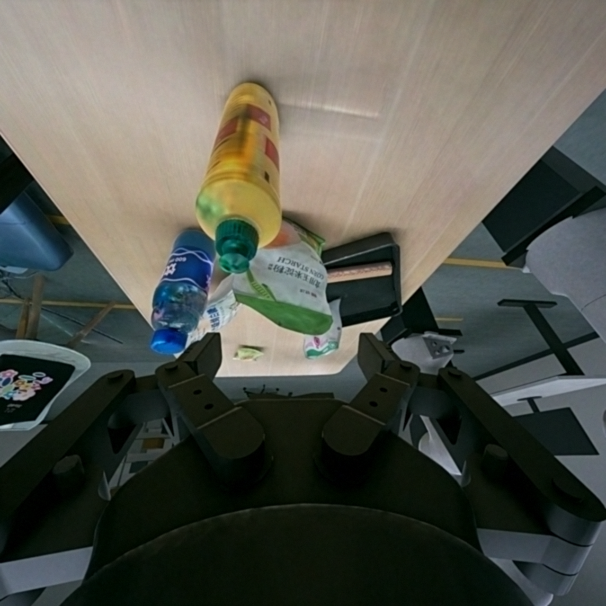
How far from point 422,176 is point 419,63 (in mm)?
133

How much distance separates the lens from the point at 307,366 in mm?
1066

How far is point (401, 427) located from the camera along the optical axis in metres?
0.088

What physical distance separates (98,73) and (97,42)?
0.025 m

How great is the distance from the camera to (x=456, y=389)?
0.295ft

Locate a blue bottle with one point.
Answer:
[187, 267]

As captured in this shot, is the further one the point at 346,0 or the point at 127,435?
the point at 346,0

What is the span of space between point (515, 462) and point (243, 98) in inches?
12.00

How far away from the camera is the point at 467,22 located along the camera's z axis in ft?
0.742

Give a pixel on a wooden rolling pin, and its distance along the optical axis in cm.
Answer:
(342, 274), 48.8 cm

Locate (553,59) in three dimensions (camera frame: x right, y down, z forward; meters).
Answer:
(0.266, -0.259, 0.252)

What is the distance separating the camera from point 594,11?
22.5 cm

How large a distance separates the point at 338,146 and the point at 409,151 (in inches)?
3.88

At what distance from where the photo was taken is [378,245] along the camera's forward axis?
1.381 ft

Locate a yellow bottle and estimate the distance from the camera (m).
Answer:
(227, 189), 0.149 m

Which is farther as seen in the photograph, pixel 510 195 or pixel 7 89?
pixel 510 195

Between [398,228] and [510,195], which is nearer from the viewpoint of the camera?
[398,228]

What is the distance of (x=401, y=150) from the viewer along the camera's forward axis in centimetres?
31.9

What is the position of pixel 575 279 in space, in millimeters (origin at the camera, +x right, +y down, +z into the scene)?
(465, -40, 405)

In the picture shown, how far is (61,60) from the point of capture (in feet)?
0.753
